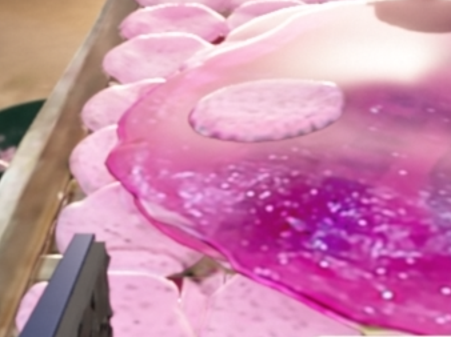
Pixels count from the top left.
Prompt: Give the horizontal offset in the image from the fingertips to the spot at pixel (426,80). In centimetres, please.
Response: Right by 6.7 cm

Prompt: The spot at pixel (426,80): still ahead of the fingertips after they advance 22 cm in the direction they face? Reply YES or NO.
Response: YES

Prompt: Give the depth of the spot at pixel (335,161) relative to the camera. In centimetres, please.
Response: Approximately 47.4 cm

